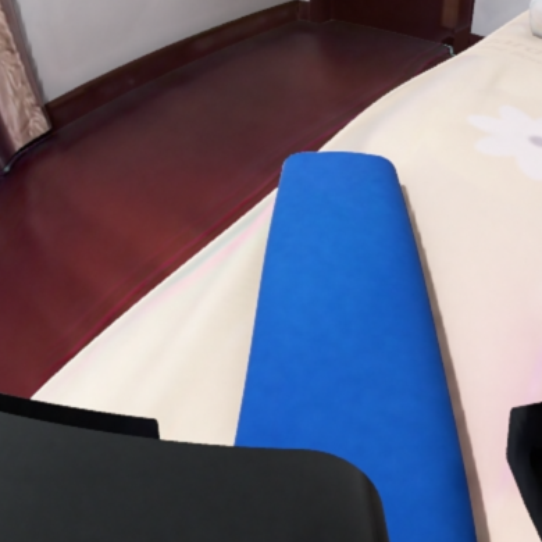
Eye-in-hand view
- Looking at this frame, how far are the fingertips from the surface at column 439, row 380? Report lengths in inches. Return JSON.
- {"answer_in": 2.3}
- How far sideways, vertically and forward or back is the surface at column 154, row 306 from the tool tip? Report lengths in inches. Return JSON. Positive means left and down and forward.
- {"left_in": 3.5, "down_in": -0.9, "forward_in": 4.2}
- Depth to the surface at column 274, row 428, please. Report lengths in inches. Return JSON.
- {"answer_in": 5.2}
